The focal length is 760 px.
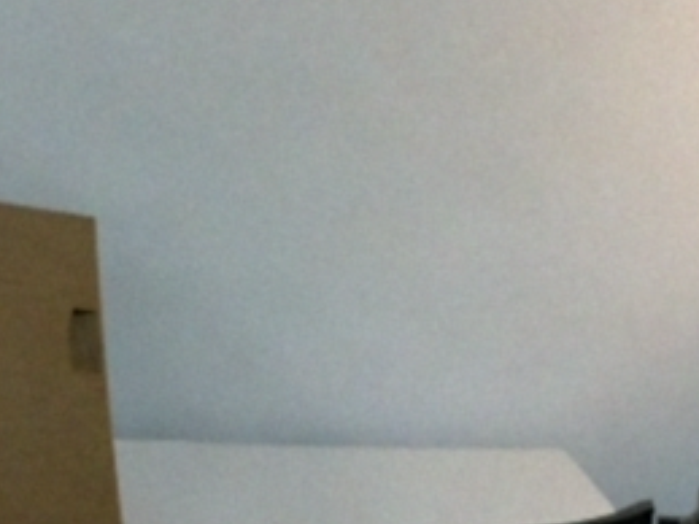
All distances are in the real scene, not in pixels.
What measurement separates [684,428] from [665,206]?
48.2cm

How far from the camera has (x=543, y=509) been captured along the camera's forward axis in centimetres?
88.6

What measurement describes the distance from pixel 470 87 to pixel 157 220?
12.60 inches

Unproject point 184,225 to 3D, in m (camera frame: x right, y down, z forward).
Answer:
(-0.147, -0.034, 0.666)

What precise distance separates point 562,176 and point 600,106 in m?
0.09

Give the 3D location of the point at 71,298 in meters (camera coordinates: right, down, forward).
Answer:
(-0.157, 0.019, 0.407)

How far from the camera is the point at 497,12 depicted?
26.92 inches

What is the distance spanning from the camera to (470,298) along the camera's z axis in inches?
33.18

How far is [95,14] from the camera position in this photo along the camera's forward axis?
549 millimetres

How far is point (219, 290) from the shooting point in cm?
71.2

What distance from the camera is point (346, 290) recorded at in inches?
30.34

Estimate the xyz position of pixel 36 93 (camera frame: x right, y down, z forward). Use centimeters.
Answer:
(-24.6, -13.9, 55.8)

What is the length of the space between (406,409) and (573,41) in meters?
0.46

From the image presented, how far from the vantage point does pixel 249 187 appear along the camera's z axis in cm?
67.4

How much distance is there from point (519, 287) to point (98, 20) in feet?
1.79

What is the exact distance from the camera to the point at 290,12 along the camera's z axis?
0.61 metres

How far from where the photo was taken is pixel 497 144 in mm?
756

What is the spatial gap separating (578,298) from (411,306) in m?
0.24
